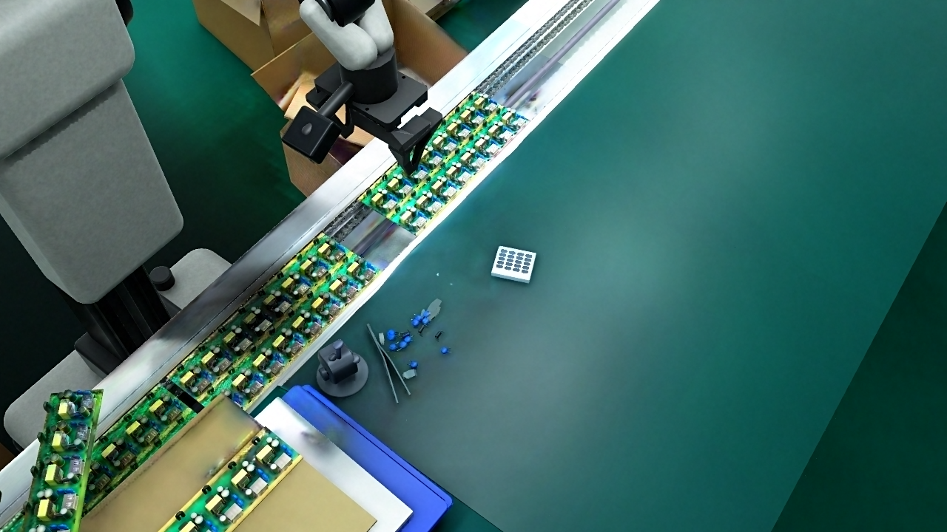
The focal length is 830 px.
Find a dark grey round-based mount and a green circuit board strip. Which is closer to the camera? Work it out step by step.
Dark grey round-based mount: pixel (343, 378), depth ≈ 85.3 cm
Green circuit board strip: pixel (46, 493), depth ≈ 69.1 cm
Depths: 69.1 < 85.3
Answer: green circuit board strip
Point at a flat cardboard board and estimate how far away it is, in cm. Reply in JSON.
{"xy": [205, 453], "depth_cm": 78.3}
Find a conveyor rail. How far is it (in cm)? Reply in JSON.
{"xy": [359, 174], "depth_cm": 106.3}
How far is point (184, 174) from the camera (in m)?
1.961
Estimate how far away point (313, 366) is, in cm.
89.0
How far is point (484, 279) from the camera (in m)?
0.958
